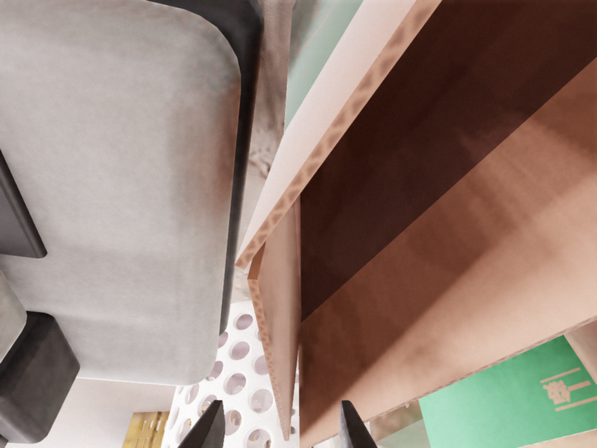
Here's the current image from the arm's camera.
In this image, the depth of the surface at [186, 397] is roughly 23.3 in.
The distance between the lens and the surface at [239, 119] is 11.3 in.
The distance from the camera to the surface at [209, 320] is 14.5 in.
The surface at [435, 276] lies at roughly 5.9 in from the camera.
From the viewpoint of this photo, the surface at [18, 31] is 6.6 in away.
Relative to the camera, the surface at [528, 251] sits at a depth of 4.6 in.
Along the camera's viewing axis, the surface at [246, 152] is 12.7 in out.
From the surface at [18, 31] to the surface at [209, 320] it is 11.4 in.
